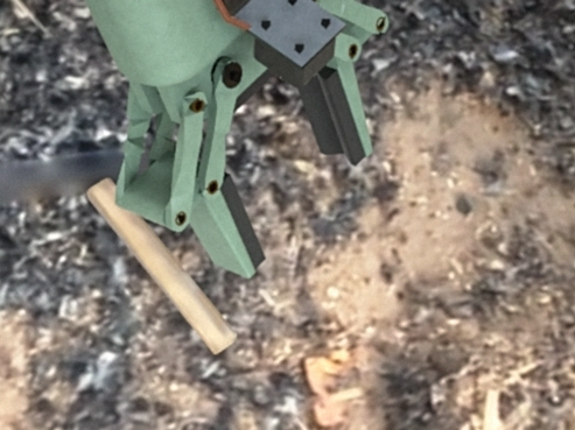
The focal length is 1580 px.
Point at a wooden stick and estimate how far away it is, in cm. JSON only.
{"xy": [208, 317], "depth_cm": 85.0}
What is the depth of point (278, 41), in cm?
59.5
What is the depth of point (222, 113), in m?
0.62
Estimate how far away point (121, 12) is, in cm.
57.2
